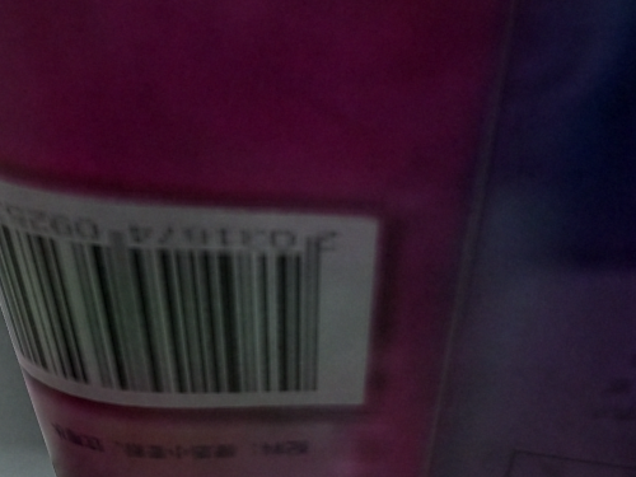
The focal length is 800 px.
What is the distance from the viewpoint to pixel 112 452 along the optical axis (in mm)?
86

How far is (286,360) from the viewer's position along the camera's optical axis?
0.252ft

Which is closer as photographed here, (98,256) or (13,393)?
(98,256)

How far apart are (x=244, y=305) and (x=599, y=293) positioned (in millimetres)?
31

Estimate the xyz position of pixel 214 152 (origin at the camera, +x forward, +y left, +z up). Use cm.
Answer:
(6.3, 0.8, 0.7)

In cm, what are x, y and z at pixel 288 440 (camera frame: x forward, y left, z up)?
(8.5, 0.3, -2.2)

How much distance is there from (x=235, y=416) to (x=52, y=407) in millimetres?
20

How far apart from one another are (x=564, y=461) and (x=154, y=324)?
45mm

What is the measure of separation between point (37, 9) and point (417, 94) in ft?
0.090

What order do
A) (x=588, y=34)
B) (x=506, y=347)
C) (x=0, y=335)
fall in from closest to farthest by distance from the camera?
(x=588, y=34) < (x=506, y=347) < (x=0, y=335)

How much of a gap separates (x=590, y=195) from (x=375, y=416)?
0.111ft

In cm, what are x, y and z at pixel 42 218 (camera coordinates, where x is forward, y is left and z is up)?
(6.9, 2.3, 0.2)

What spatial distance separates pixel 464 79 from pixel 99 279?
0.036 m

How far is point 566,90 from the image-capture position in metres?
0.056

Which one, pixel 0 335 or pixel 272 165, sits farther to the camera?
pixel 0 335

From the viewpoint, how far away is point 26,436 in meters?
0.125

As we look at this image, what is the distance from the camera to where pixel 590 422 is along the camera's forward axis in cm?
7.9

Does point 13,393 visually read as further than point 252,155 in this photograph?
Yes

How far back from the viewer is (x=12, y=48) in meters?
0.060

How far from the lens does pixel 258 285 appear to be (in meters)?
0.071

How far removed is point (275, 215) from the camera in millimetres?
66

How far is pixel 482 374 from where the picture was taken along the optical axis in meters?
0.077

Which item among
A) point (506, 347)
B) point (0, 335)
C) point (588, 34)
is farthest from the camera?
point (0, 335)
